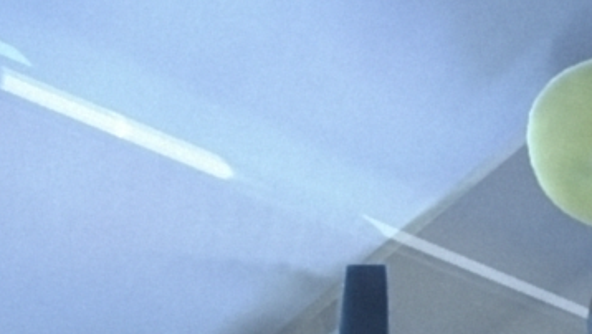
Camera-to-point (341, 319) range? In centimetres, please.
around 14.3 centimetres
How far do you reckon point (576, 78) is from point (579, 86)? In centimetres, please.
around 0.3 centimetres
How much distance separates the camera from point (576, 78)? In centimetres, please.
around 18.2 centimetres
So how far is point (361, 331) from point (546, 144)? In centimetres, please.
around 6.5 centimetres
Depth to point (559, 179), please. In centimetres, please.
around 18.4 centimetres
